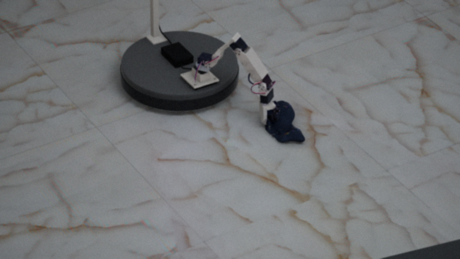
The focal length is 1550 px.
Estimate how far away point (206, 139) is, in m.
4.453
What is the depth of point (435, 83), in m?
4.704
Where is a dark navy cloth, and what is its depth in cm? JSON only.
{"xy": [292, 133], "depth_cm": 443.2}
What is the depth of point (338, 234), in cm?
411.8
